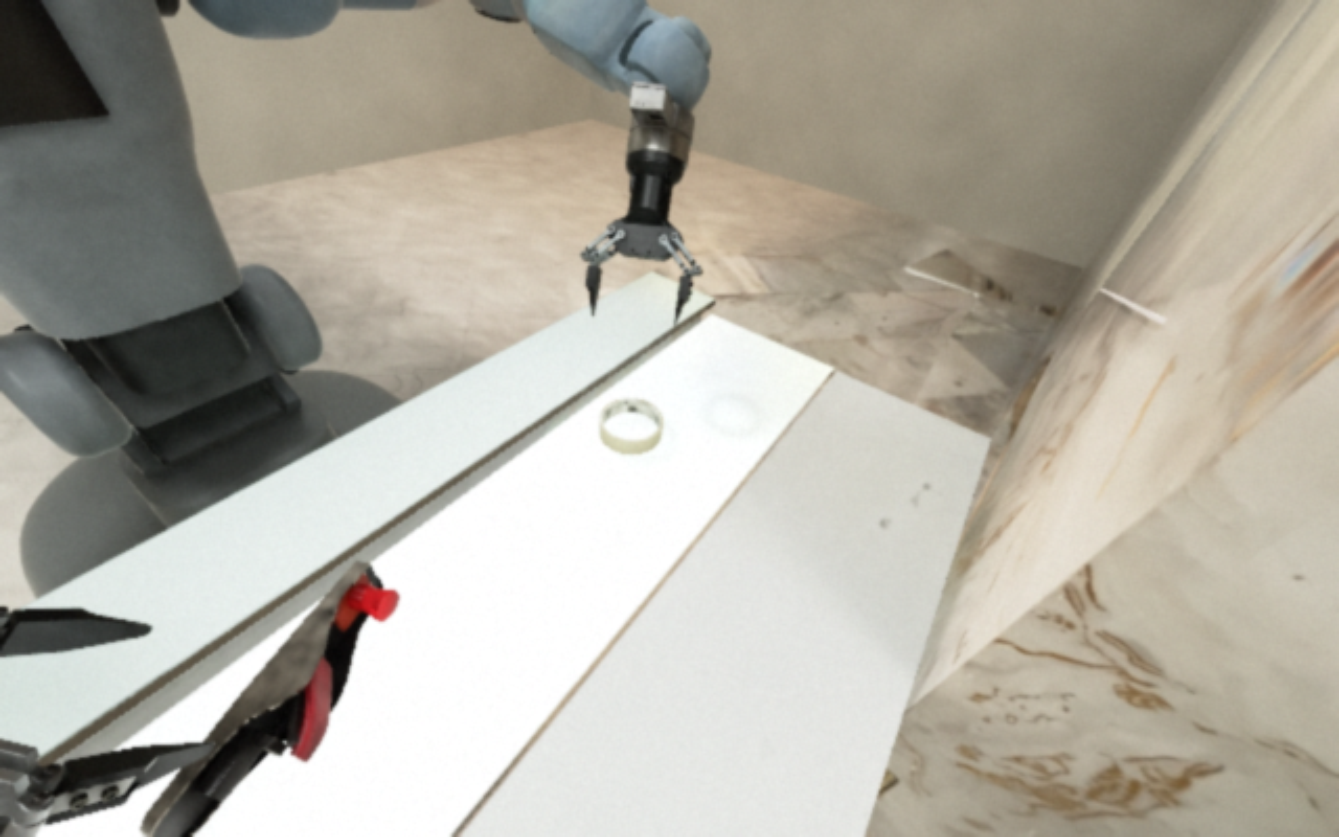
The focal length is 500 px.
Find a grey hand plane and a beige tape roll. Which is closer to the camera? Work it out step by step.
Grey hand plane: at (291, 679), depth ≈ 37.1 cm
Beige tape roll: at (643, 442), depth ≈ 63.3 cm
Compare the depths: 37.1 < 63.3
Closer to the camera: grey hand plane
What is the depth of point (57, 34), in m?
0.38
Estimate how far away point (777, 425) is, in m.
0.71
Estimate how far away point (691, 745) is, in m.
0.41
